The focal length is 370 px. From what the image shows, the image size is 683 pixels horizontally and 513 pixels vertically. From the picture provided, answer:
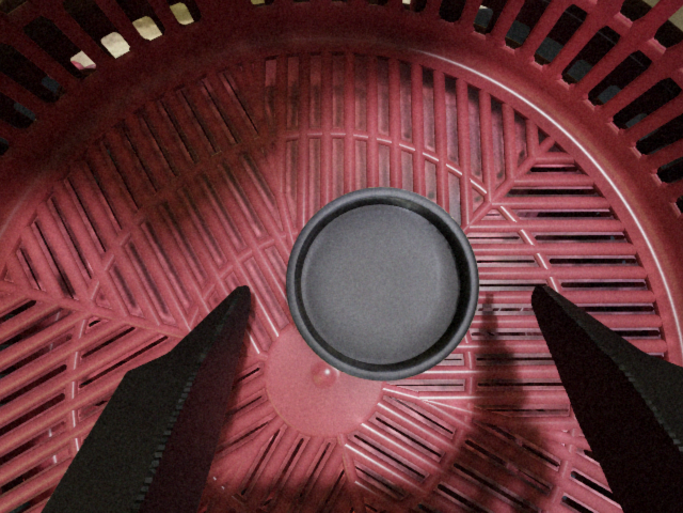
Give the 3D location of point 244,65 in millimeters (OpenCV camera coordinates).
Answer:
(-35, -70, 137)

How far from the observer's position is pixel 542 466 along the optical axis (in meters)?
0.12

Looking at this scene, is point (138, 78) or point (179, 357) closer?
point (179, 357)

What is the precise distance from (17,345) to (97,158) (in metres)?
0.07

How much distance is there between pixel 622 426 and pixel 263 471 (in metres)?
0.10

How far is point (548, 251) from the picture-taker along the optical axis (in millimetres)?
125

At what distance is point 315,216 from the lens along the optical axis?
108 mm

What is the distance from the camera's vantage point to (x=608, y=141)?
0.402ft

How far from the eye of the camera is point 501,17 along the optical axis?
116 millimetres

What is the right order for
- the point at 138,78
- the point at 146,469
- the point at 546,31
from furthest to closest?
the point at 138,78 > the point at 546,31 > the point at 146,469

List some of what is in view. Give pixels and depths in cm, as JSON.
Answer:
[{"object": "black round cap", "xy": [421, 289], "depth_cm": 11.3}, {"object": "pink plastic basket", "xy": [438, 108], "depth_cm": 13.2}]

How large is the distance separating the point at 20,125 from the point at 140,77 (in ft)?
0.13

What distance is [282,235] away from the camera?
12.9 cm

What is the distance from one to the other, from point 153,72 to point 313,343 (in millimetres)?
113

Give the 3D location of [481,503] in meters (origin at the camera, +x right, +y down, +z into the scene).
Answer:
(0.045, 0.079, 0.116)

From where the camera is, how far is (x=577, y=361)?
0.08 m

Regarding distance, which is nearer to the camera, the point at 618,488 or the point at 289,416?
the point at 618,488

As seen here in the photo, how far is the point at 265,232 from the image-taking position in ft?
0.43
